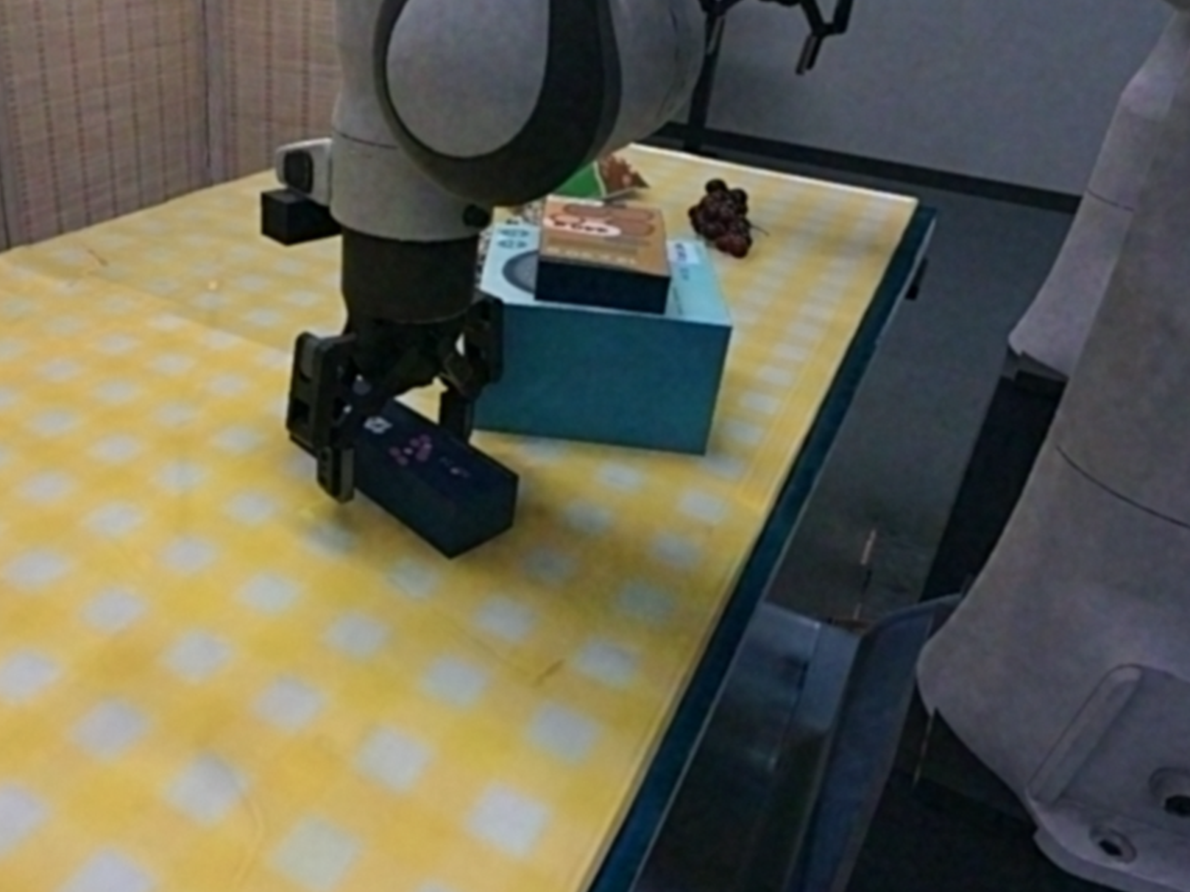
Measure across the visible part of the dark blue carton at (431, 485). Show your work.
Real size ≈ 6.2 cm
Edge pixels: (405, 525), (463, 438)
Size in pixels = sqrt((463 - 405)^2 + (525 - 438)^2) = 105 px
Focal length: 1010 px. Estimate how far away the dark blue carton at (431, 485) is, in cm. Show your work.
Depth = focal length * real size / size in pixels = 1010 * 6.2 / 105 = 59.6 cm
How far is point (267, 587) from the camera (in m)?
0.524
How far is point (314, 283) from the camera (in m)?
0.903
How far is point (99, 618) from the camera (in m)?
0.493
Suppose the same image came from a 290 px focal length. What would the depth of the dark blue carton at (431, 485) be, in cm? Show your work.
Depth = focal length * real size / size in pixels = 290 * 6.2 / 105 = 17.1 cm
